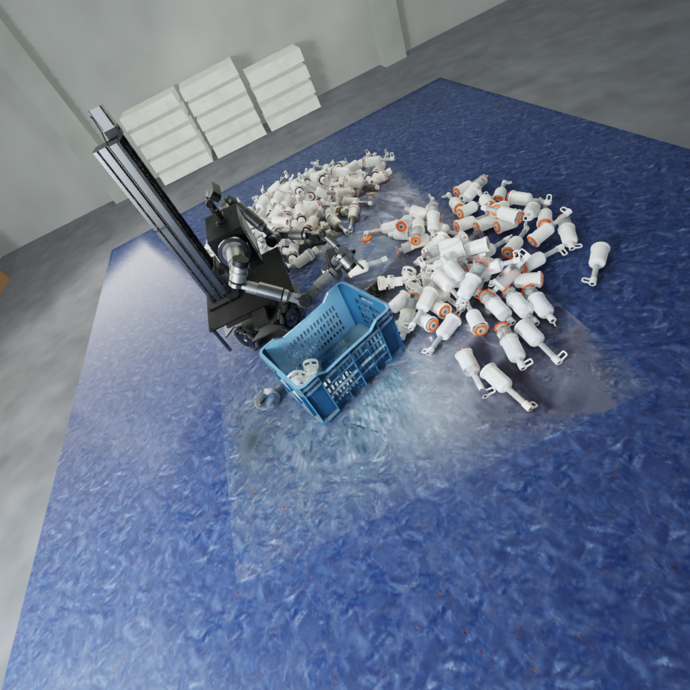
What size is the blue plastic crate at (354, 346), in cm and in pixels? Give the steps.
Physical size: about 62.4 cm
Edges: (288, 392), (383, 300)
Size in the image = sqrt((383 - 288)^2 + (392 - 300)^2) = 132 px
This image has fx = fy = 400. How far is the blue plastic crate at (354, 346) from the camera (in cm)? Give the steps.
Depth = focal length * physical size / size in the image = 400 * 62.4 / 132 = 189.1 cm
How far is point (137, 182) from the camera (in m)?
1.72
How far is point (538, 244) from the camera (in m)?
2.13
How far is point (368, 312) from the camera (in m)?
2.06
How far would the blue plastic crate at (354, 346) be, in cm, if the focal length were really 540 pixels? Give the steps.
Depth = focal length * physical size / size in the image = 540 * 62.4 / 132 = 255.3 cm
